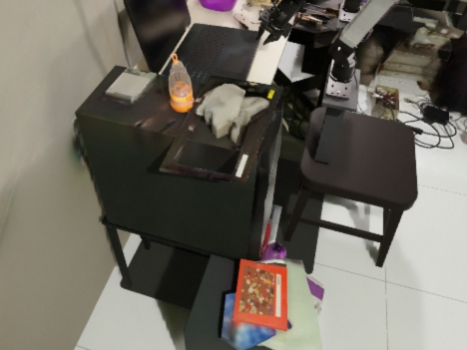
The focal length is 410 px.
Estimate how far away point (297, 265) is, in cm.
116.0
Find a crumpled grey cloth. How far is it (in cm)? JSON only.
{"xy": [224, 104], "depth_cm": 90.1}
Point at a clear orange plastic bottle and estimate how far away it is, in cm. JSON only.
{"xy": [184, 102], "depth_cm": 93.7}
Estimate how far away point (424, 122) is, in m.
2.32
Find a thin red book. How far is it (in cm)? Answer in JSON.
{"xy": [264, 308], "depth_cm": 104.3}
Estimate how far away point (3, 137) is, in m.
0.87
